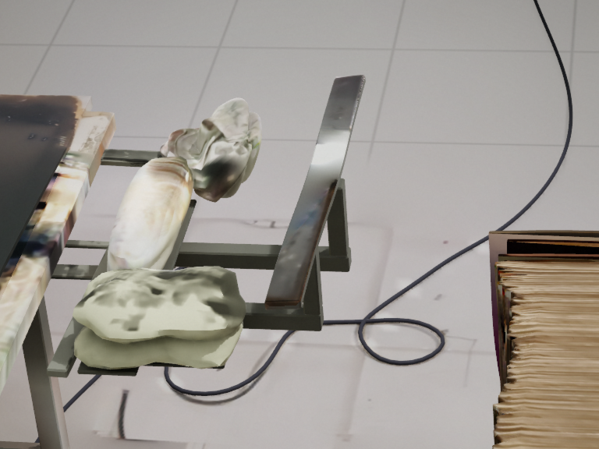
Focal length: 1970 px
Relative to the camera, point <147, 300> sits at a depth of 2.30 m.
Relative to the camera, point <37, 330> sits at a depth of 2.86 m.
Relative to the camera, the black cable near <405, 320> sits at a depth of 3.58 m.
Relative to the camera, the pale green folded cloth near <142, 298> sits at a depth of 2.30 m.
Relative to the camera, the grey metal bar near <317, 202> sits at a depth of 2.31 m.
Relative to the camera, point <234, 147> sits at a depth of 2.55 m.
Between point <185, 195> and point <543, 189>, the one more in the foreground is point <185, 195>.
